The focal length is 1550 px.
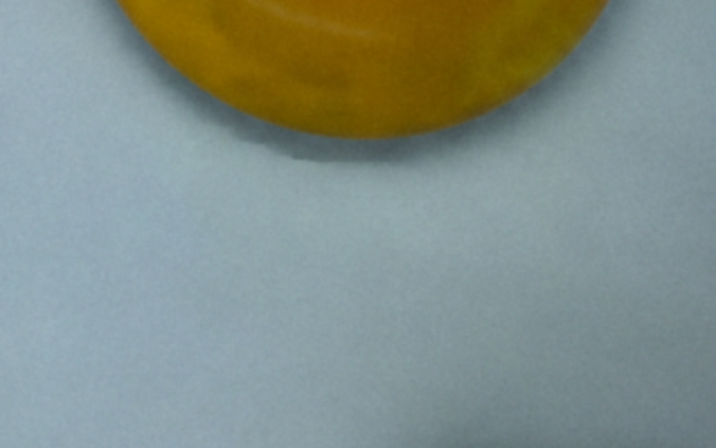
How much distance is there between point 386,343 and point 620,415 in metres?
0.030

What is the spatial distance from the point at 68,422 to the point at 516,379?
5.5 centimetres

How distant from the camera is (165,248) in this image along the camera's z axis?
0.627 feet

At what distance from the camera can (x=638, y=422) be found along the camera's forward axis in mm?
194

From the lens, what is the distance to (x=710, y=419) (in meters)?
0.195

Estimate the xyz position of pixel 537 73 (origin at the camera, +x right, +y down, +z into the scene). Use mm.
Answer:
(22, -18, 193)

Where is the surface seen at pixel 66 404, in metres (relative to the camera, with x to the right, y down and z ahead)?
(-0.035, 0.022, 0.187)

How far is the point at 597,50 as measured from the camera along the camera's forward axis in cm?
20.1

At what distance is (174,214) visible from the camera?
19.2cm

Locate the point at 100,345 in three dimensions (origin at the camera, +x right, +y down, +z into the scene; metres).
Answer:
(-0.032, 0.015, 0.188)

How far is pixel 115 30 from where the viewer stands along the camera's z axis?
19.5 centimetres

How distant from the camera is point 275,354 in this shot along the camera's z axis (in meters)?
0.190

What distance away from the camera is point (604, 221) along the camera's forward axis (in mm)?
197

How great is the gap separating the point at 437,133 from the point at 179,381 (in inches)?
1.77

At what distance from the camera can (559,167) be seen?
19.8 centimetres
